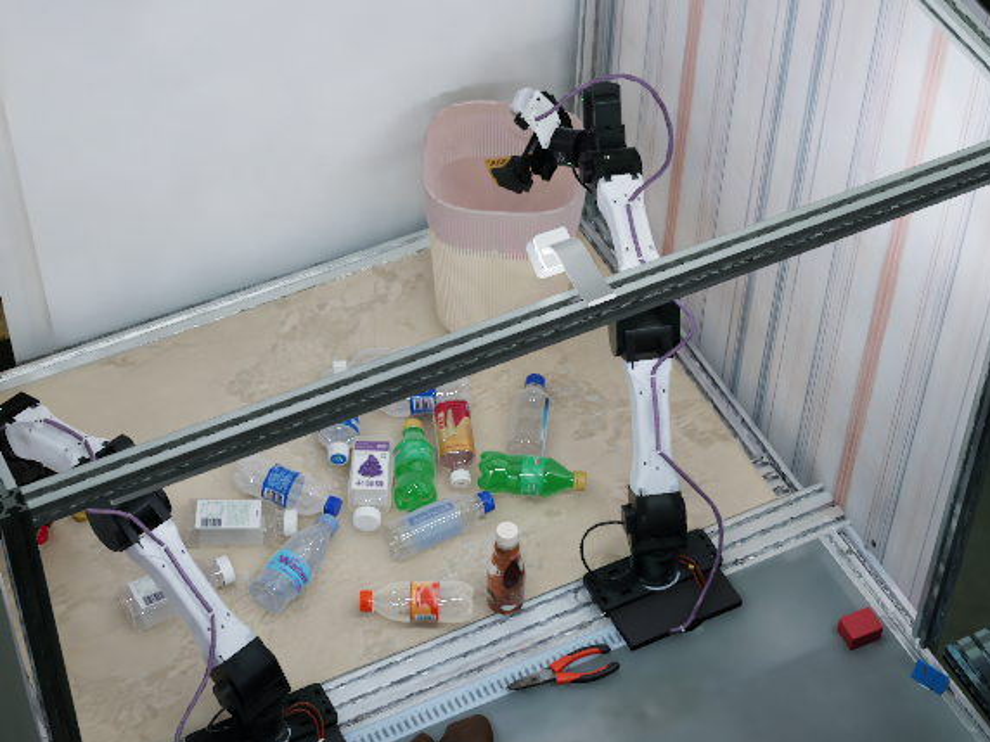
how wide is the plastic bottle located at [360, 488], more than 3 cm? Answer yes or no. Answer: yes
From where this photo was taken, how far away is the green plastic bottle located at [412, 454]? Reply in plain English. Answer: Roughly 335 cm from the viewpoint.
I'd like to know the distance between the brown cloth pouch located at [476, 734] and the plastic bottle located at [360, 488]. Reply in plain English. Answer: I get 44 cm.
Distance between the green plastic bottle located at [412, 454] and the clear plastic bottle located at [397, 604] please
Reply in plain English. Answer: About 26 cm apart.
